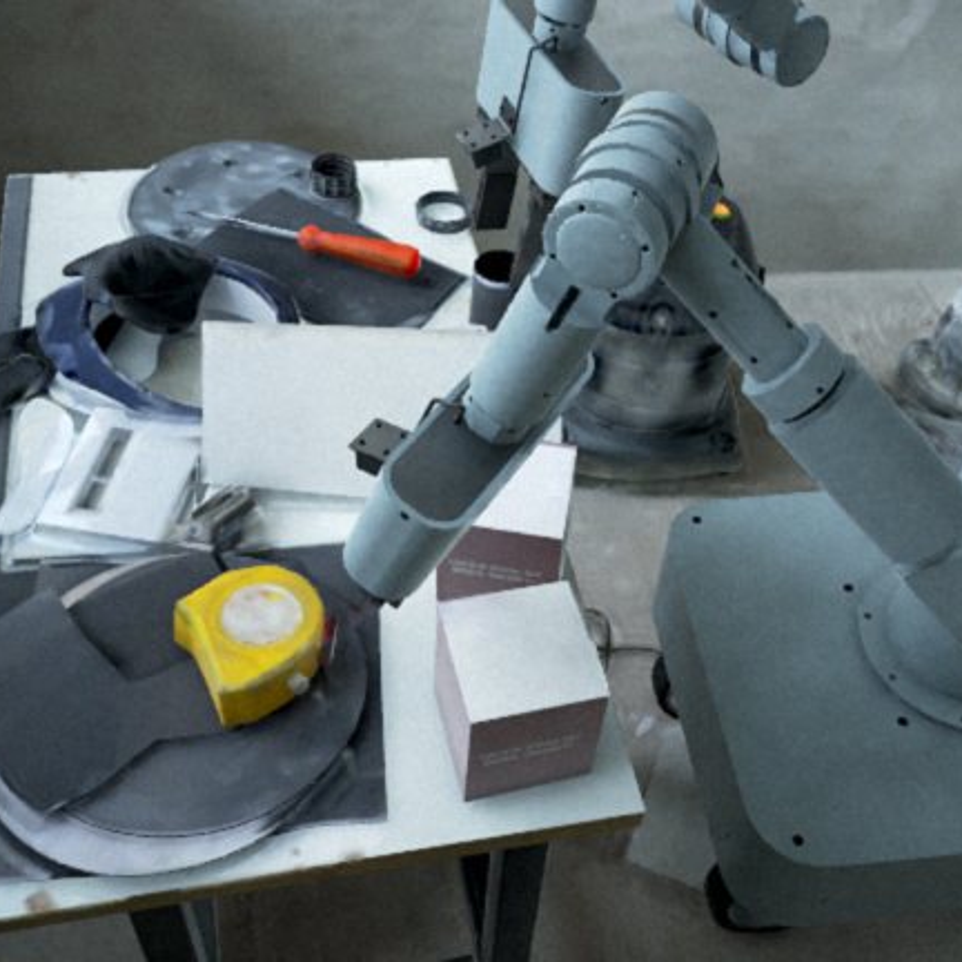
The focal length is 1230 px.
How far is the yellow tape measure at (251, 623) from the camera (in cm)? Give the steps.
Actual size ≈ 9.1 cm
Edge pixels: (224, 574), (293, 696)
Size in pixels = √((293 − 224)² + (696 − 574)²) = 140 px
Depth = focal length × actual size ÷ size in pixels = 1230 × 9.1 ÷ 140 = 80.0 cm
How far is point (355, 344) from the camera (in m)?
0.915
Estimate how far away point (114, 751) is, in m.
0.740
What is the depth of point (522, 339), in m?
0.548
